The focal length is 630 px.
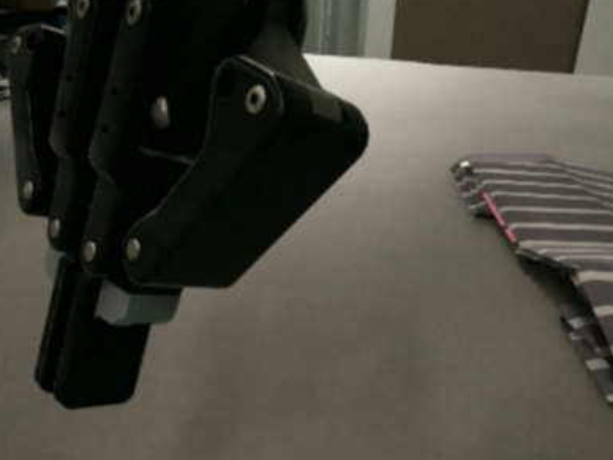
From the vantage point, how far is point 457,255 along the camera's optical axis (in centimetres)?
41.0

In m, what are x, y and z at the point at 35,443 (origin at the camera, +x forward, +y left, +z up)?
(0.241, 0.104, -0.082)

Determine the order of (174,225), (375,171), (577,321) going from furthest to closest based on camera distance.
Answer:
(375,171)
(577,321)
(174,225)

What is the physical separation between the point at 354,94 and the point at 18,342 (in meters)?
0.646

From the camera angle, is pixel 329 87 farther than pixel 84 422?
Yes

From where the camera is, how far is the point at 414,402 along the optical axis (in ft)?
0.890

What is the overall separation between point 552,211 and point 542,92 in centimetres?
55.9

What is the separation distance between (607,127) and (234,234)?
733 millimetres

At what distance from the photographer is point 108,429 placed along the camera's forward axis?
0.817 ft

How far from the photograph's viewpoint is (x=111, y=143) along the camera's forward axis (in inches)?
5.79

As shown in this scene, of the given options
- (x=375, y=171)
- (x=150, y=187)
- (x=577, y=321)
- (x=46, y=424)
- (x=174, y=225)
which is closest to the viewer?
(x=174, y=225)

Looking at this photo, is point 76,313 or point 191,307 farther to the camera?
point 191,307

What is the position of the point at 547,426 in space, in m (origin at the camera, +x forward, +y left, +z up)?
(0.260, -0.101, -0.082)

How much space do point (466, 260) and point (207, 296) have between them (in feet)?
0.552

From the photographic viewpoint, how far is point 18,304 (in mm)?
333

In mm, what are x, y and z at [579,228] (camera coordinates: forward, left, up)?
(421, -183, 1)

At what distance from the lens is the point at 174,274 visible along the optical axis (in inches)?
5.62

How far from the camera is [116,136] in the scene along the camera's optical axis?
0.480ft

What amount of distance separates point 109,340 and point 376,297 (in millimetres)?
208

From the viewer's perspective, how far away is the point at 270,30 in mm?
136

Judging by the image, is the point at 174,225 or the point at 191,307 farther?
the point at 191,307

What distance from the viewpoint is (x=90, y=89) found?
0.162m

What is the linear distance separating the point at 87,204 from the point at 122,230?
2.1 centimetres
